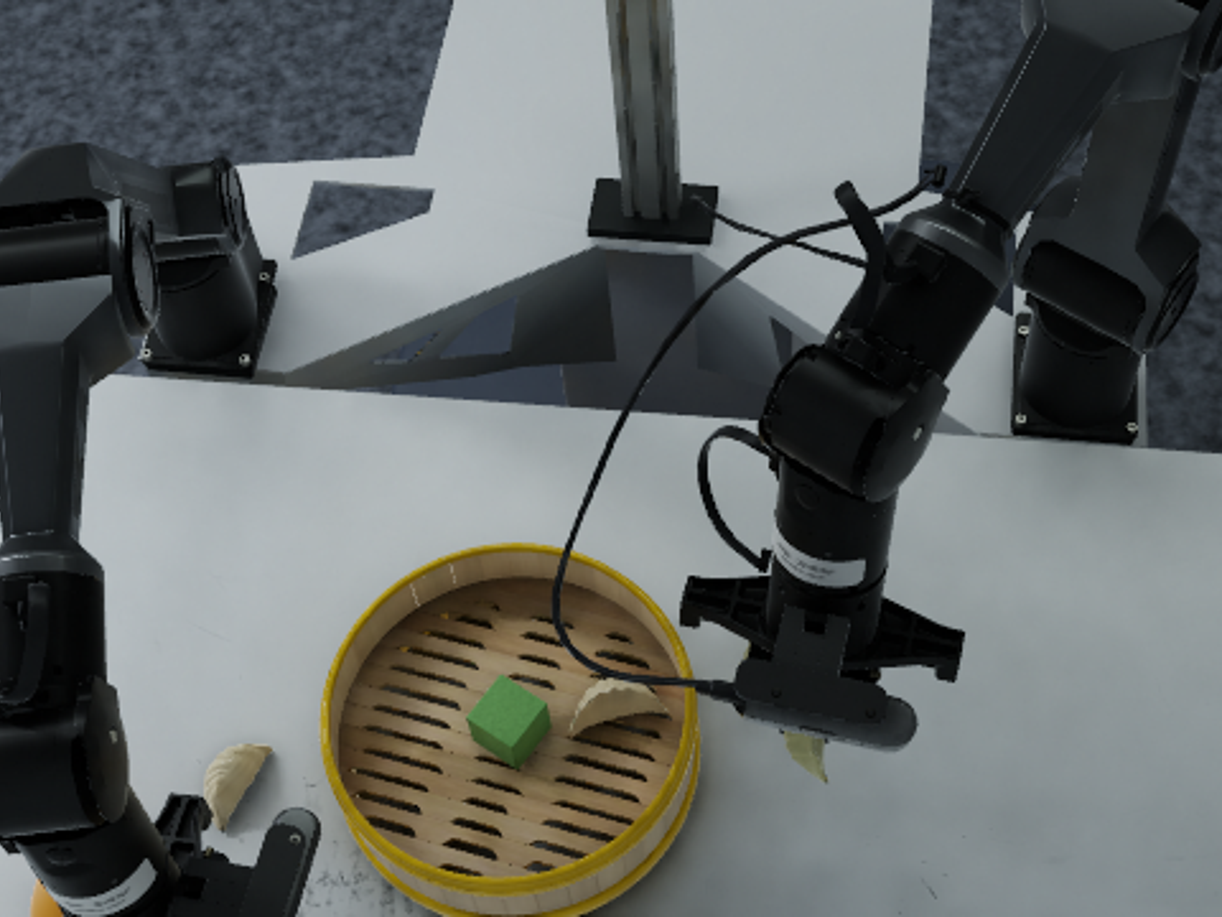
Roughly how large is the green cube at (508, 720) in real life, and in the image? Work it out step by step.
Actual size ~ 4.2 cm
Endpoints: (481, 699), (537, 743)
Apparent size = sqrt((537 - 481)**2 + (743 - 699)**2) = 71 px
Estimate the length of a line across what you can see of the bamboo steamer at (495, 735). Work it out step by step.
Actual size ~ 22.9 cm
Endpoints: (372, 602), (633, 885)
Apparent size = sqrt((633 - 372)**2 + (885 - 602)**2) = 385 px
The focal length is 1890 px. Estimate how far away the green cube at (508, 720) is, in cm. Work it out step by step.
Distance from the camera = focal length * actual size / apparent size = 1890 * 4.2 / 71 = 111.8 cm
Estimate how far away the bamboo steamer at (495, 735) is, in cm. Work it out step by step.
Distance from the camera = focal length * actual size / apparent size = 1890 * 22.9 / 385 = 112.4 cm
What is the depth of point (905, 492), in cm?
121.3
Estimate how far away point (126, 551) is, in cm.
123.8
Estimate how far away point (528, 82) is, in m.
1.446
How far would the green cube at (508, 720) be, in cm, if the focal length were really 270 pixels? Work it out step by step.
Distance from the camera = focal length * actual size / apparent size = 270 * 4.2 / 71 = 16.0 cm
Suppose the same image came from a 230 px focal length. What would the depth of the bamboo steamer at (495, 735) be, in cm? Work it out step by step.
Distance from the camera = focal length * actual size / apparent size = 230 * 22.9 / 385 = 13.7 cm
